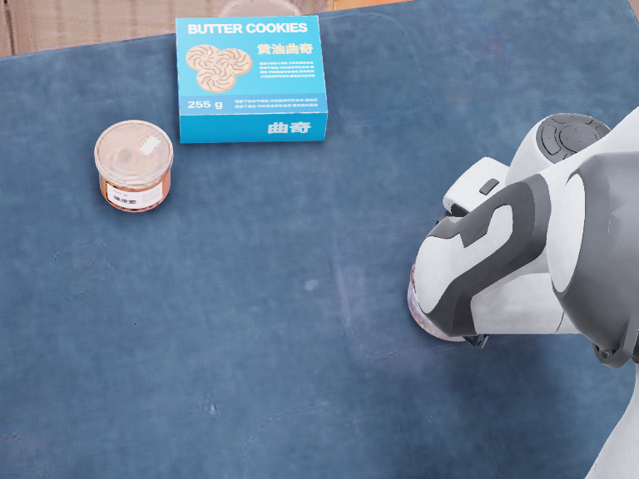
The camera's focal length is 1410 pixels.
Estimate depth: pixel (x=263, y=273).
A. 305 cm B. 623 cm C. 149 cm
C.
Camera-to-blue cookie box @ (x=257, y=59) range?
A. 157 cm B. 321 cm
A.
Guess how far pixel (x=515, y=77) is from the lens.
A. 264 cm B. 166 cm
B.
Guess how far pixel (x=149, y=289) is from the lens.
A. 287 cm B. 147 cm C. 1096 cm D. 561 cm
B.
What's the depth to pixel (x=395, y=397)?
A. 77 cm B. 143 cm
B.
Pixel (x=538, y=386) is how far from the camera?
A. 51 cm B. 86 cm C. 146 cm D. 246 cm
C.
